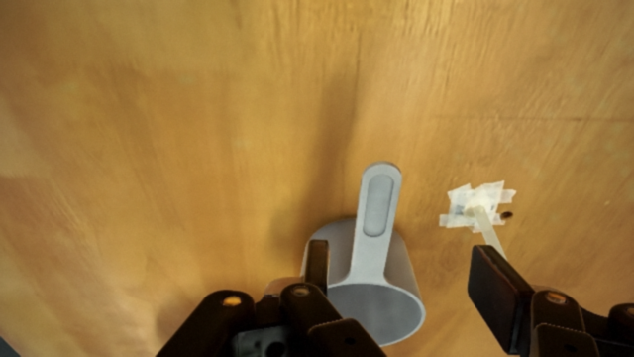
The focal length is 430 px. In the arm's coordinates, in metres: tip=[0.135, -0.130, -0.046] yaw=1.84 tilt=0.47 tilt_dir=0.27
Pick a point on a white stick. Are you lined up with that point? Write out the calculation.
White stick: at (481, 214)
Spot straight below the gripper: (385, 182)
Error right in the image ≈ 0.076 m
Error up in the image ≈ -0.068 m
Image right, in the arm's axes = (cos(yaw), sin(yaw)) = (cos(1.84), sin(1.84)) = (-0.266, 0.964)
Image up, in the arm's axes = (-sin(yaw), cos(yaw)) = (-0.964, -0.266)
Move = error right × image right + error up × image up = 0.076 × (-0.266, 0.964) + (-0.068) × (-0.964, -0.266) = (0.045, 0.091) m
Goal = tip + move = (0.135, -0.130) + (0.045, 0.091) = (0.180, -0.039) m
Length of the move = √(0.045² + 0.091²) = 0.102 m
Lined up (within 0.02 m)? 0.102 ≥ 0.02, so no
